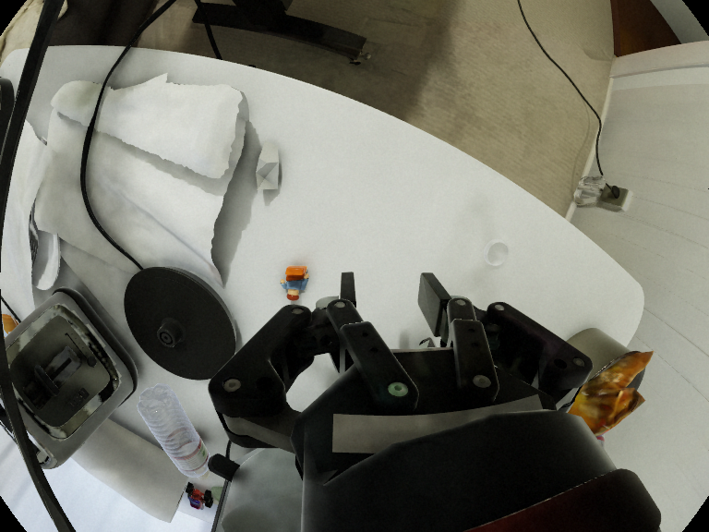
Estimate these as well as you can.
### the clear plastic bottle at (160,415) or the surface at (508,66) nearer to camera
The clear plastic bottle at (160,415).

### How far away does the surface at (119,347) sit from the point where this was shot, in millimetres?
About 276 mm.

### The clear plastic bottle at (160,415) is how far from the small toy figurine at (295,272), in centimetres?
About 25.7 cm.

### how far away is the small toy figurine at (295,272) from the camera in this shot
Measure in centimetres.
About 24.8 cm.

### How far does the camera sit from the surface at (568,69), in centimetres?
About 78.0 cm.

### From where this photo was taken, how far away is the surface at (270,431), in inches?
About 2.8 in.

